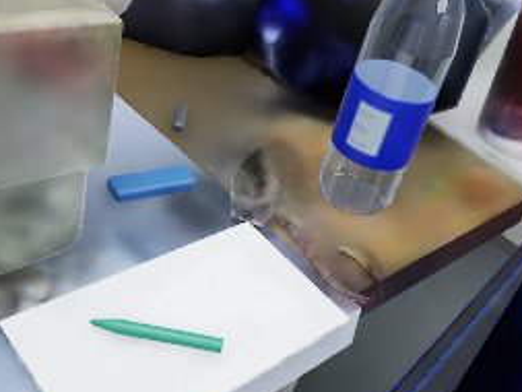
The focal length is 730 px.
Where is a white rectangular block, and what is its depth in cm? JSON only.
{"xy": [254, 327], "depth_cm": 46.7}
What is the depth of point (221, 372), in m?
0.432
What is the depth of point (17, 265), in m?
0.454
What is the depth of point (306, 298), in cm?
49.9
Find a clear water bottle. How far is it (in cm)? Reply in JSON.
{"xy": [399, 110], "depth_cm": 53.3}
